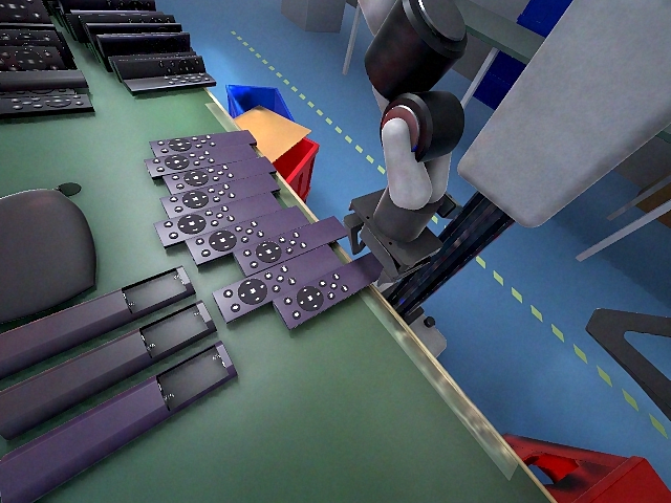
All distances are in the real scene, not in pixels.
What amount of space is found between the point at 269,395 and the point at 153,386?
0.353 feet

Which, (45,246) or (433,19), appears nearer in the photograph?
(433,19)

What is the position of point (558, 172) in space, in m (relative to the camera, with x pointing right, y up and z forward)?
(0.307, 0.109, 0.365)

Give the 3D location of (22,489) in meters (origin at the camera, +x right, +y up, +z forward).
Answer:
(-0.227, -0.173, 0.192)

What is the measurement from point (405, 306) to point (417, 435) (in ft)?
2.208

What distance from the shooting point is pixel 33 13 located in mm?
454

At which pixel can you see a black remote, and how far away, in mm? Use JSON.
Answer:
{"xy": [33, 110], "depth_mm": 413}

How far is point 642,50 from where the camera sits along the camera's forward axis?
274 mm

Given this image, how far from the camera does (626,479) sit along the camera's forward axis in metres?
0.645

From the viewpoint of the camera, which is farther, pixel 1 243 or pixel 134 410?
pixel 1 243

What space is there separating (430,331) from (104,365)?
1051 mm

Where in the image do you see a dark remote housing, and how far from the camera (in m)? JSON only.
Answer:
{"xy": [145, 302], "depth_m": 0.296}

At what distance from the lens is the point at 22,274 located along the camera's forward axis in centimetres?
27.1

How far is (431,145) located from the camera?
21.4 cm

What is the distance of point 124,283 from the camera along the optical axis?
0.308 m

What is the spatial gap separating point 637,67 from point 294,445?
20.72 inches

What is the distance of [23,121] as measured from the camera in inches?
16.36

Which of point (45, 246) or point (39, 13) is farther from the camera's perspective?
point (39, 13)

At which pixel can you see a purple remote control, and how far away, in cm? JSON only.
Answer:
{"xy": [307, 297], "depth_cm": 33.3}

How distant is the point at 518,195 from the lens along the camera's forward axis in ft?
1.356
